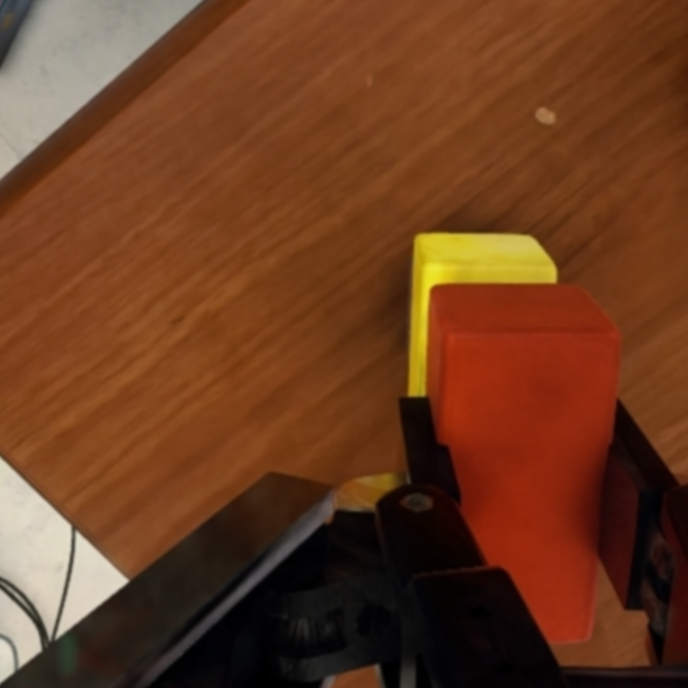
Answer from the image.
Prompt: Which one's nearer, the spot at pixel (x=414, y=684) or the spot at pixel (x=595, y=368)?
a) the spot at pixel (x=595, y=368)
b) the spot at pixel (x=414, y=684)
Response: b

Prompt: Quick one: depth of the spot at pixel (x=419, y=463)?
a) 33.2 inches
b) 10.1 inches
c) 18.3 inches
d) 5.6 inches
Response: d

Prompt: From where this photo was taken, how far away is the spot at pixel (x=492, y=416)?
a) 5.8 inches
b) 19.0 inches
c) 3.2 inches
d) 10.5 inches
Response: a

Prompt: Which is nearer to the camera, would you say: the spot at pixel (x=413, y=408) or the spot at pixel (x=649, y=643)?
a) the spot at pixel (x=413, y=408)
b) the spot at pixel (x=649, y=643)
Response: b

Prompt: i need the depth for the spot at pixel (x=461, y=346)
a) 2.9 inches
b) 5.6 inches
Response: b

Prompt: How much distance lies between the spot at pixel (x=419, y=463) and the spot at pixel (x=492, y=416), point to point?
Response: 0.6 inches.

